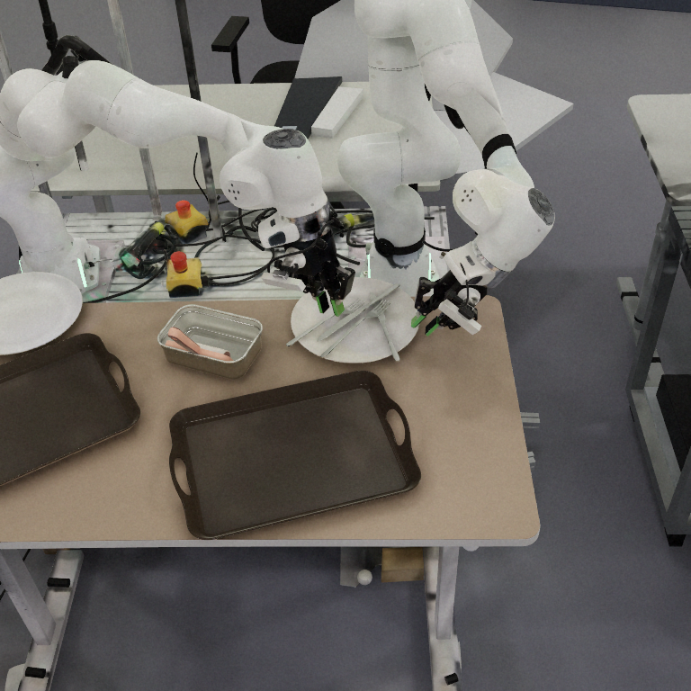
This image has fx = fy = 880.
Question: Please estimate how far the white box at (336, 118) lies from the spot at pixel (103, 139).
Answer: My estimate is 0.70m.

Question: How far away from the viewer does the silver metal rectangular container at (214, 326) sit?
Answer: I'd estimate 1.77m.

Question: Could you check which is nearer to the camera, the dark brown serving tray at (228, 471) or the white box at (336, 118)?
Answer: The dark brown serving tray, by the look of it.

